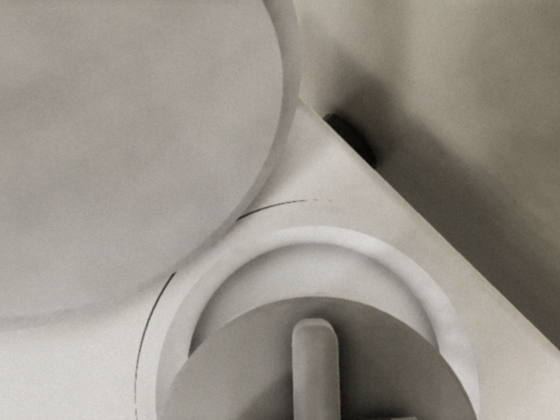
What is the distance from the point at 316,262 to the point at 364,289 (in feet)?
0.07

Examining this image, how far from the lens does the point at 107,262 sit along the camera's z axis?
4.52 inches

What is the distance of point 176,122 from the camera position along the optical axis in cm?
10.0

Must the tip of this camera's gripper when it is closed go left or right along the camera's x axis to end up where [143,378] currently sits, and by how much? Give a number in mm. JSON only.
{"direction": "left", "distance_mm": 48}

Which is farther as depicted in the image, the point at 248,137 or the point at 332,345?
the point at 248,137

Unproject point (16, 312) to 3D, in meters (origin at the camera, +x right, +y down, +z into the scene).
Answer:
(-0.062, 0.024, 0.107)

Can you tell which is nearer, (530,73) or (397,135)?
(530,73)

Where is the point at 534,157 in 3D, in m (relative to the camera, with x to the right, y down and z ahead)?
(0.077, -0.016, 0.130)

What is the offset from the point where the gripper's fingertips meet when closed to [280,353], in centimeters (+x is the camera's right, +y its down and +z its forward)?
(-0.7, -1.9, 0.1)

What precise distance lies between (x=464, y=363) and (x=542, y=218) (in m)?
0.06

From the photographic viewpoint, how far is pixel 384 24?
143 millimetres

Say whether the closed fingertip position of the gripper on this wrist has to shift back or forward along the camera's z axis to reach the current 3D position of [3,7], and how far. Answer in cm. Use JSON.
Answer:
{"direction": "back", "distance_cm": 1.9}

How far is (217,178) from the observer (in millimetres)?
120

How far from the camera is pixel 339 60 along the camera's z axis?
0.19m

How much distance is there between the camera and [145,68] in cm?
8.7

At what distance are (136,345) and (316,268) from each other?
72 millimetres

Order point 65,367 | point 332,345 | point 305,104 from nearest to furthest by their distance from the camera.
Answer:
point 332,345, point 65,367, point 305,104

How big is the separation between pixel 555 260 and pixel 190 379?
0.14 metres

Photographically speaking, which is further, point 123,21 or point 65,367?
point 65,367

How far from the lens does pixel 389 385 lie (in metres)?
0.09

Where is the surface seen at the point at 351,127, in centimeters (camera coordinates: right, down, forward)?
(3.6, -4.2, 22.3)

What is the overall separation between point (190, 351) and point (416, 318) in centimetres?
8.7

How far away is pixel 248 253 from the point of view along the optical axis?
161 mm

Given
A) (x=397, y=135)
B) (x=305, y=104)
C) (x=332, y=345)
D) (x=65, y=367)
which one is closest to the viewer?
(x=332, y=345)

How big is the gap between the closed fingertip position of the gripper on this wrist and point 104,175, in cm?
7.2

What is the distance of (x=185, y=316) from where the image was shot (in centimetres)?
15.2

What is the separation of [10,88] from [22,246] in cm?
3.6
